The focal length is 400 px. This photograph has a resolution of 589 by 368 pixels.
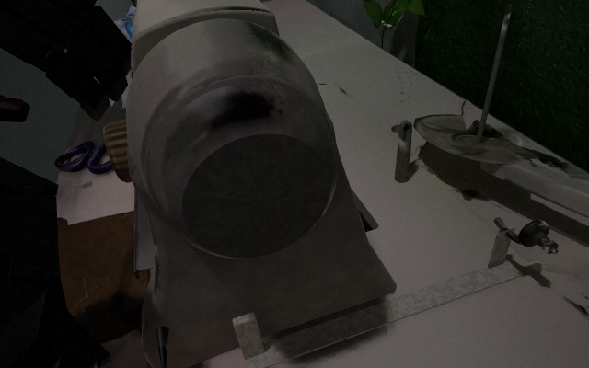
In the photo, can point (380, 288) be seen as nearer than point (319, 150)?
No

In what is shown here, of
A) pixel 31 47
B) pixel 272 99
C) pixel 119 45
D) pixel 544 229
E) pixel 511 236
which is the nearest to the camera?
pixel 272 99

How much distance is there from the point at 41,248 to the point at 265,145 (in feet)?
0.32

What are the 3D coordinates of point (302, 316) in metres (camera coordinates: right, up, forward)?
(0.006, -0.097, 0.292)

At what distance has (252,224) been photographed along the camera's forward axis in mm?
167

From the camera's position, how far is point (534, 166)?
33.8 centimetres

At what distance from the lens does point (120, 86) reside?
1.592ft

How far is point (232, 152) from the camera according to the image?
146 mm

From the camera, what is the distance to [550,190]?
12.56 inches

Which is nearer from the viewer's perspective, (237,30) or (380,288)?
(237,30)

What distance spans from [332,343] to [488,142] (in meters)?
0.26

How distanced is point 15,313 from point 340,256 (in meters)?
0.18

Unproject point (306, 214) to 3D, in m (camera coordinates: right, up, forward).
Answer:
(0.005, -0.014, 0.175)

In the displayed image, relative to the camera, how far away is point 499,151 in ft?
1.18

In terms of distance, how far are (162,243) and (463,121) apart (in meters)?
0.36

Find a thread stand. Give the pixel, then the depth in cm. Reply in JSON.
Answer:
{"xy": [491, 144], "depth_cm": 39.9}

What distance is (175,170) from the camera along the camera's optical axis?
14.8 centimetres

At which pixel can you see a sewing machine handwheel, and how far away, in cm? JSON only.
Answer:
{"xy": [275, 156], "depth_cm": 15.3}

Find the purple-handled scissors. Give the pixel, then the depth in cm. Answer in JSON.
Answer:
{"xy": [90, 154], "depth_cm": 51.7}

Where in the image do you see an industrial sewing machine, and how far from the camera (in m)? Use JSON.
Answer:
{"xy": [168, 42], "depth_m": 0.193}

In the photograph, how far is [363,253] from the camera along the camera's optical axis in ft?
0.90
